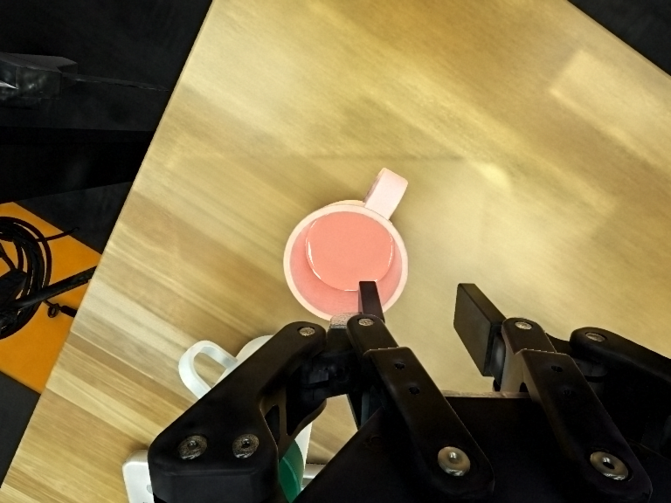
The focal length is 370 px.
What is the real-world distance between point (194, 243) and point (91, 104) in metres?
0.960

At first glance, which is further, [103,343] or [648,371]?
[103,343]

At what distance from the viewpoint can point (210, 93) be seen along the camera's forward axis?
0.234m

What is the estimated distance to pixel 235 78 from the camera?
9.04 inches

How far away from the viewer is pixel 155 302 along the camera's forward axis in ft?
0.926

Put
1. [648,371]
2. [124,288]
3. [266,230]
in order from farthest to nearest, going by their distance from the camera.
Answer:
1. [124,288]
2. [266,230]
3. [648,371]

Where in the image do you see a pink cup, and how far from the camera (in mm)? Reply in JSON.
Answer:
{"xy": [350, 248], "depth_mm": 217}

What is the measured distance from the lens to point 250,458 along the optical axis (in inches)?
2.60

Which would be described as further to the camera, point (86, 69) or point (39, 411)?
point (86, 69)

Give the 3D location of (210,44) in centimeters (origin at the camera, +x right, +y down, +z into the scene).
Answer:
(-7.6, -12.6, 22.6)

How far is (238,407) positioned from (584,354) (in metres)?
0.097

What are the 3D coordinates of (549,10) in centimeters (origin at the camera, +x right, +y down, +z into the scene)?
(11.6, -13.1, 20.2)

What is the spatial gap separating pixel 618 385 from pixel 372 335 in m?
0.075

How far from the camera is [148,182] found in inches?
10.05

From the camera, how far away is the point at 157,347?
0.964 feet

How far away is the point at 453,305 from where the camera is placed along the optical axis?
0.257m

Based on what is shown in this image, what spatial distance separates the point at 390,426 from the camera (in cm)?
7.8

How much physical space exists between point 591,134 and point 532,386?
197 mm
